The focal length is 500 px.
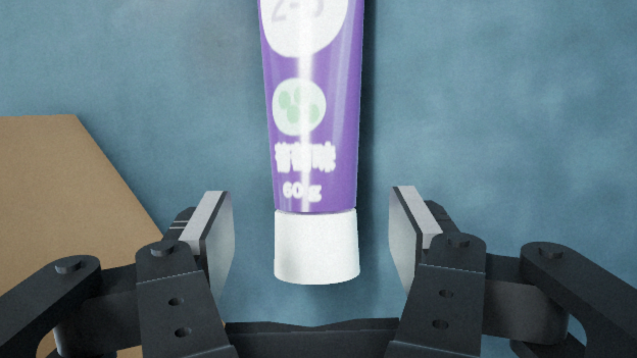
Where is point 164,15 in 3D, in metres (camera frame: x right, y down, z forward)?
(-0.067, -0.072, 0.218)

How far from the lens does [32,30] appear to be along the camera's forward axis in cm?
23.5

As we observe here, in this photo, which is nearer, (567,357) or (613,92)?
(567,357)

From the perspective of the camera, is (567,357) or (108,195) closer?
(567,357)

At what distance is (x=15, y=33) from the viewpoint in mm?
237

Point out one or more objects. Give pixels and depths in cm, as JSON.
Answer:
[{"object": "toothpaste tube", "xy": [303, 36], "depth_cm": 18.1}]

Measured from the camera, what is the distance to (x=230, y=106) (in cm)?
21.7

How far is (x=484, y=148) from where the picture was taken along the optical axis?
0.20m

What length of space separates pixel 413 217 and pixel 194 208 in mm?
65

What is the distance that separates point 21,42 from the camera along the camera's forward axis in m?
0.24

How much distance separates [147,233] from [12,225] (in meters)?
0.06

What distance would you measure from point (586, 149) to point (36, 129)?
0.717 feet

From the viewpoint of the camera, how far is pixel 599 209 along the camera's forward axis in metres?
0.19

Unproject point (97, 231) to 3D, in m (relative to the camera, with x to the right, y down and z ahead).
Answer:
(-0.089, 0.021, 0.199)

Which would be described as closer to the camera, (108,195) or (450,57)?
(450,57)

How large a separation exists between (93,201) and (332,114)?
0.354ft

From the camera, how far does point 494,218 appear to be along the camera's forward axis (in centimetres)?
19.8

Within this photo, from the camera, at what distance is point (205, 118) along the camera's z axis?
220mm
